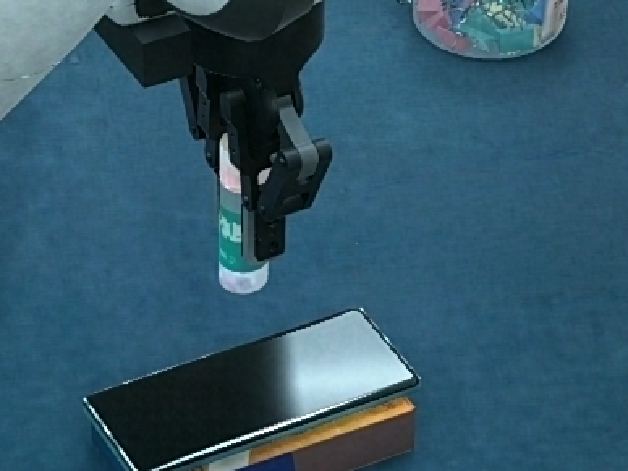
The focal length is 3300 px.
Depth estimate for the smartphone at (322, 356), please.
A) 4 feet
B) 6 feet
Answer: B)
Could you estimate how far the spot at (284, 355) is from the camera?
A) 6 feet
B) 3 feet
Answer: A)
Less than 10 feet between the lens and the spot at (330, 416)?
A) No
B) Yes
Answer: B)
